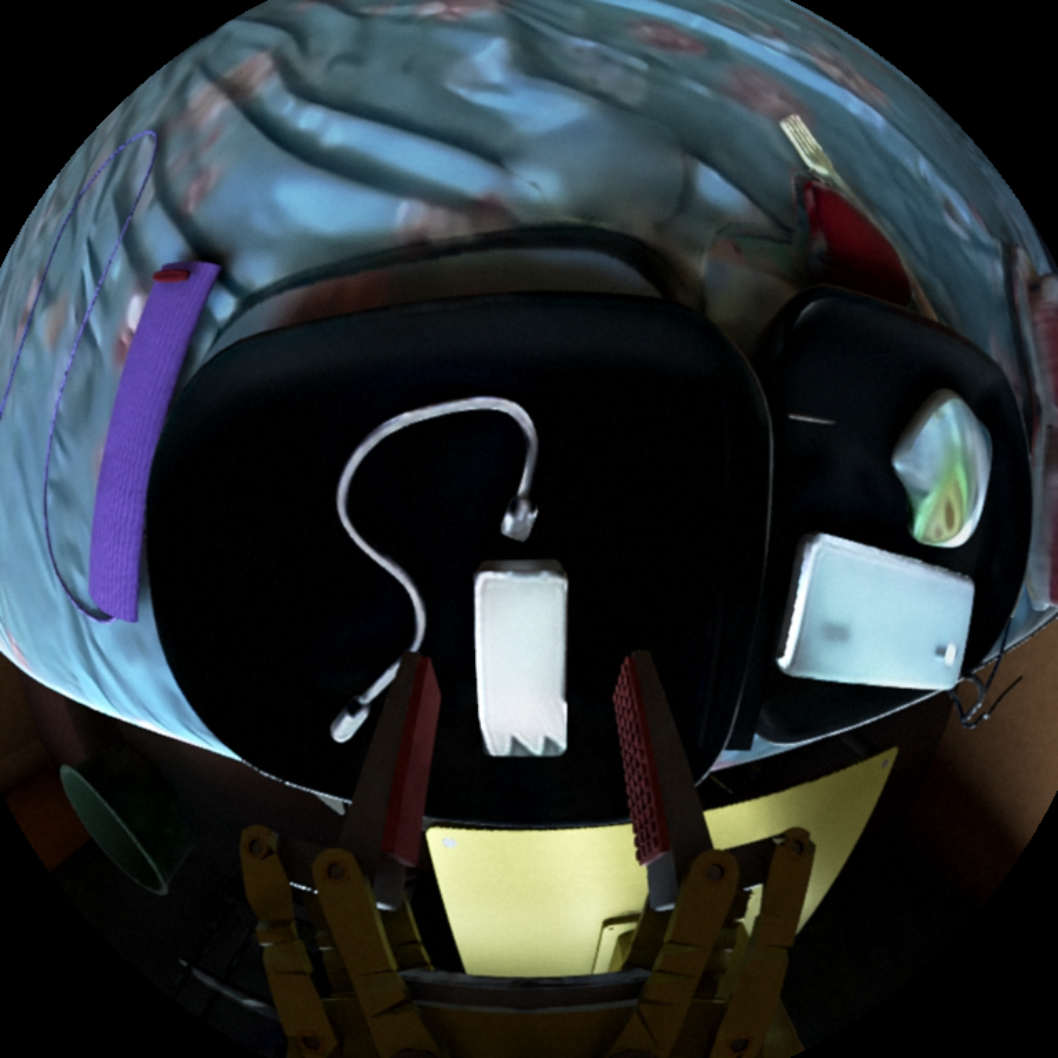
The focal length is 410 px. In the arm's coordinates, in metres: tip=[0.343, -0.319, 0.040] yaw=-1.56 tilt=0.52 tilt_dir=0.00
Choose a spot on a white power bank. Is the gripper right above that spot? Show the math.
White power bank: pixel (911, 615)
Where the gripper would land: (526, 654)
Gap right in the image ≈ 0.181 m
Gap up in the image ≈ 0.003 m
Image right, in the arm's axes = (cos(yaw), sin(yaw)) = (cos(-1.56), sin(-1.56)) = (0.011, -1.000)
Image up, in the arm's axes = (-sin(yaw), cos(yaw)) = (1.000, 0.011)
Move = gap right × image right + gap up × image up = 0.181 × (0.011, -1.000) + 0.003 × (1.000, 0.011) = (0.005, -0.181) m
Target = tip + move = (0.343, -0.319) + (0.005, -0.181) = (0.348, -0.500) m
Length of the move = √(0.005² + (-0.181)²) = 0.181 m
Lined up (within 0.02 m)? 0.181 ≥ 0.02, so no
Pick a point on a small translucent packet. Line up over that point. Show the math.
Small translucent packet: pixel (955, 438)
Where the gripper would land: (526, 654)
Gap right in the image ≈ 0.206 m
Gap up in the image ≈ 0.089 m
Image right, in the arm's axes = (cos(yaw), sin(yaw)) = (cos(-1.56), sin(-1.56)) = (0.011, -1.000)
Image up, in the arm's axes = (-sin(yaw), cos(yaw)) = (1.000, 0.011)
Move = gap right × image right + gap up × image up = 0.206 × (0.011, -1.000) + 0.089 × (1.000, 0.011) = (0.091, -0.205) m
Target = tip + move = (0.343, -0.319) + (0.091, -0.205) = (0.434, -0.524) m
Length of the move = √(0.091² + (-0.205)²) = 0.224 m
Lined up before moving (within 0.02 m)? 0.224 ≥ 0.02, so no
